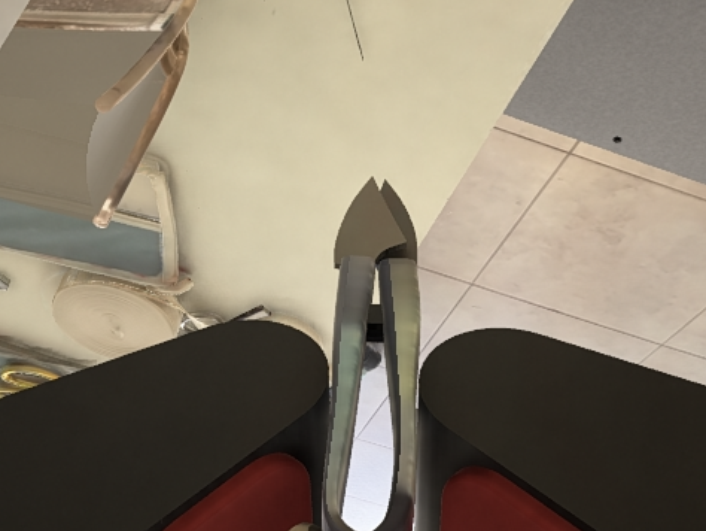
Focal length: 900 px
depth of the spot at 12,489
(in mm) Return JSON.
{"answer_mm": 113}

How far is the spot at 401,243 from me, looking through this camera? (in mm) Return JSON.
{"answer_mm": 162}

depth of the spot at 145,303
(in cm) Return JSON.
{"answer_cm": 67.0}

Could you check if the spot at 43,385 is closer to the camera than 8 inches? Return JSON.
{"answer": true}

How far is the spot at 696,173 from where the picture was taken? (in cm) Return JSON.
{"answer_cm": 97.9}

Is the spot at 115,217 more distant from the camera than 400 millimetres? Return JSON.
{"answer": true}

